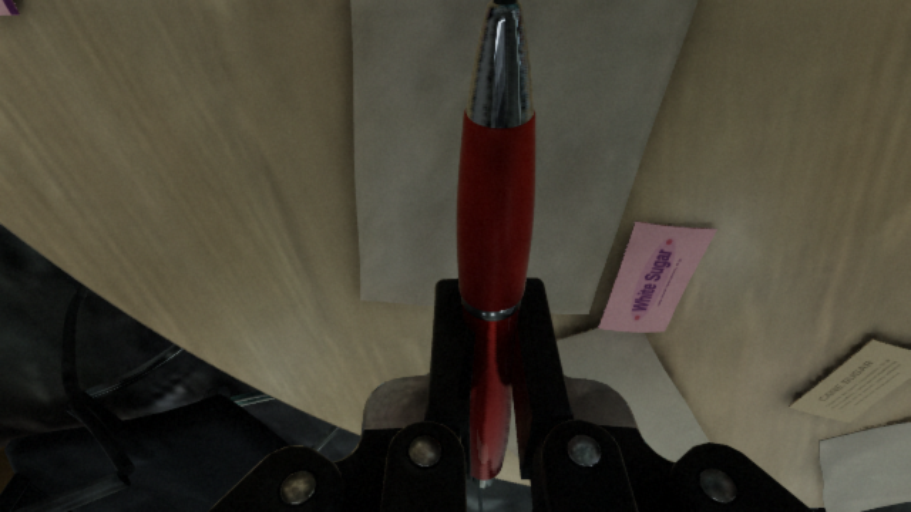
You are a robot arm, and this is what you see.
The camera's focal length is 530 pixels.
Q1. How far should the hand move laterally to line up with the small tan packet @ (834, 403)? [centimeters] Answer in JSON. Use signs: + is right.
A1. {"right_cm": 20}

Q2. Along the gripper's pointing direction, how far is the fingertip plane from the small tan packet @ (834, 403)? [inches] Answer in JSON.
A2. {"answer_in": 3}

